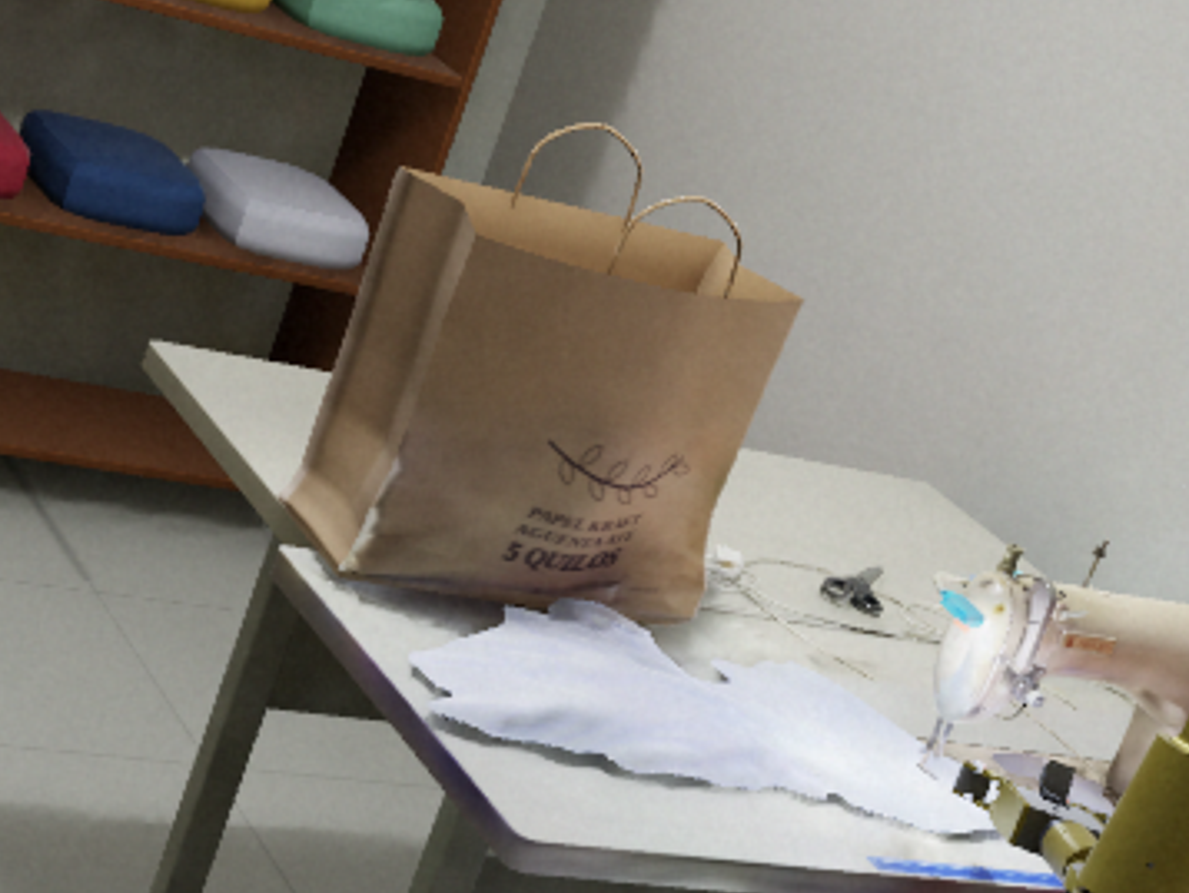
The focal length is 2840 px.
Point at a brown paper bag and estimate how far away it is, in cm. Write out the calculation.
Location: (469, 403)
Edges: (352, 311), (743, 442)
Span in the image = √((743 − 352)² + (442 − 311)²) = 412 px
Real span ≈ 43.0 cm
Depth = focal length × real span ÷ span in the image = 2840 × 43.0 ÷ 412 = 296.4 cm
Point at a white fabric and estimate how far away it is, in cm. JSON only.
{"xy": [822, 748], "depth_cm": 285.0}
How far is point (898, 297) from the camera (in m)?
4.35
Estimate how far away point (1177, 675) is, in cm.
295.9
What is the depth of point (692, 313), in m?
2.81
